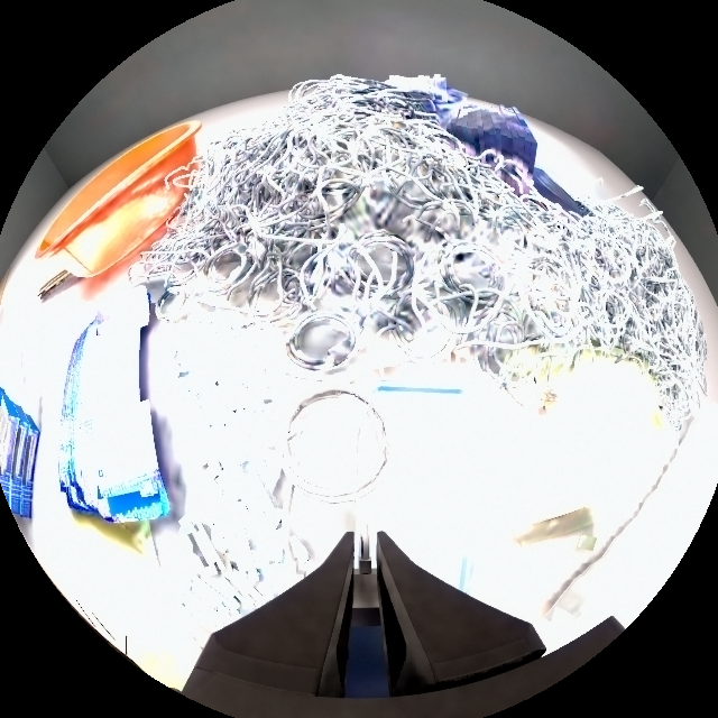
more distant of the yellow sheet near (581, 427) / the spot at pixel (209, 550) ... the yellow sheet near (581, 427)
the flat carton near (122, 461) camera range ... 5.1 inches
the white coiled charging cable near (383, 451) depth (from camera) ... 4.0 inches
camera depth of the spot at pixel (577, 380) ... 6.8 inches
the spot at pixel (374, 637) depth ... 3.8 inches
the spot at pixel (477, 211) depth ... 6.5 inches
